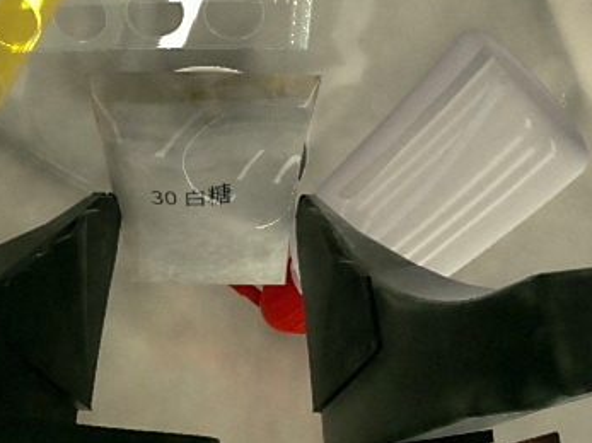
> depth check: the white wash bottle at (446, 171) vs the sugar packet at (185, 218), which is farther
My answer is the sugar packet.
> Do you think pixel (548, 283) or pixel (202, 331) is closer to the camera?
That would be pixel (548, 283).
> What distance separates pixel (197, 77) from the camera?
I'd say 115 millimetres.
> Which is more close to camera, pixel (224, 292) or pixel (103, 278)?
Pixel (103, 278) is in front.
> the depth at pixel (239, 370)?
It's 219 millimetres away.
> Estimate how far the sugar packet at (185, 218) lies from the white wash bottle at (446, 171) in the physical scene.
~80 millimetres
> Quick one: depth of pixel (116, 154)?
Somewhere near 129 millimetres.
